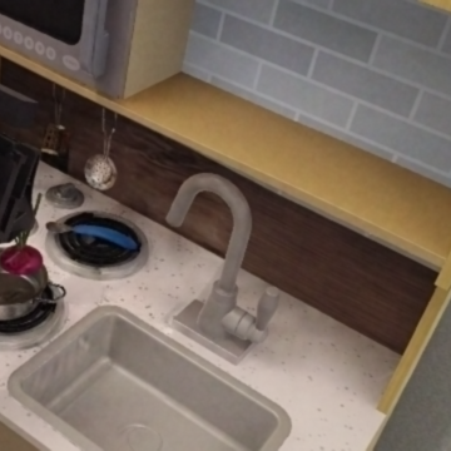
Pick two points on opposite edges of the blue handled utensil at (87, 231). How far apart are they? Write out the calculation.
Actual size: about 11.7 cm
Edges: (46, 223), (135, 242)
Apparent size = sqrt((135 - 46)^2 + (242 - 223)^2) = 91 px
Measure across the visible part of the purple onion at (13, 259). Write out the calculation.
Actual size: about 4.4 cm
Edges: (0, 266), (36, 248)
Apparent size = sqrt((36 - 0)^2 + (266 - 248)^2) = 40 px
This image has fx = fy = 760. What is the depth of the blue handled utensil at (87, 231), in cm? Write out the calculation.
Depth = focal length * actual size / apparent size = 760 * 11.7 / 91 = 97.7 cm
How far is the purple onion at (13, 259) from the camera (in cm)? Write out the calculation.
Depth = focal length * actual size / apparent size = 760 * 4.4 / 40 = 83.6 cm
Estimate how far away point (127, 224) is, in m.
1.021
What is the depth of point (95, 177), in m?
0.997
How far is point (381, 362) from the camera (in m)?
0.893
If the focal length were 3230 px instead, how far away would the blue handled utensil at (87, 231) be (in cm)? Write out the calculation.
Depth = focal length * actual size / apparent size = 3230 * 11.7 / 91 = 415.3 cm
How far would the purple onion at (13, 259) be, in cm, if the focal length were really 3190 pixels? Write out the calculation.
Depth = focal length * actual size / apparent size = 3190 * 4.4 / 40 = 350.9 cm
